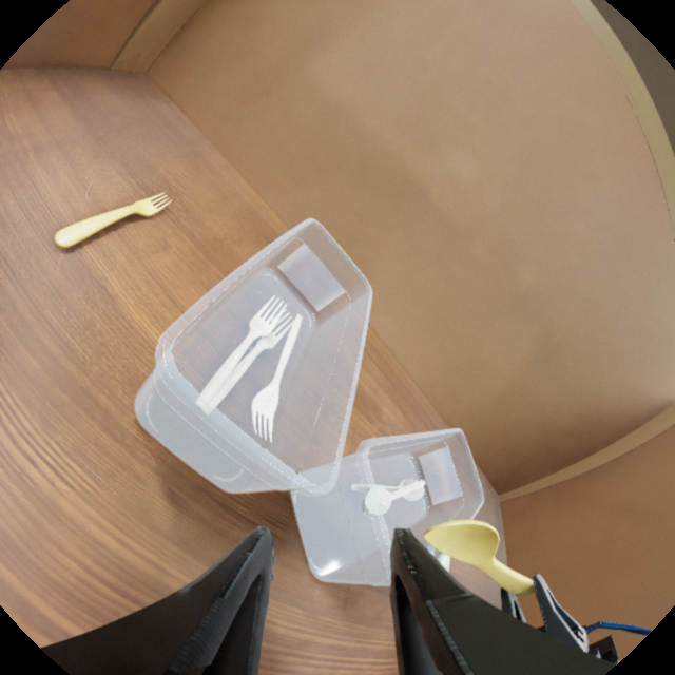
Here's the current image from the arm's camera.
Query: Report the depth value at the yellow spoon located at (477, 536). Report lengths in m.
Result: 0.115
Query: Distance of the cream yellow fork located at (102, 220) from the lens in m?
Result: 0.202
Query: What depth would a depth sensor at the camera report for the white spoon located at (387, 498) in m?
Result: 0.330
Query: Tell me how far it is between the point at (34, 215) and the cream yellow fork located at (102, 220). Report lengths in m.
Result: 0.073
Query: Which is farther away in this picture, the point at (632, 196) or the white fork located at (265, 398)?
Result: point at (632, 196)
Query: How far into the scene is the point at (374, 146), counting from the camera in m?
Result: 0.424
Query: How much further from the camera does the point at (479, 441) appear to be than the point at (34, 215) in m?
Result: 0.579
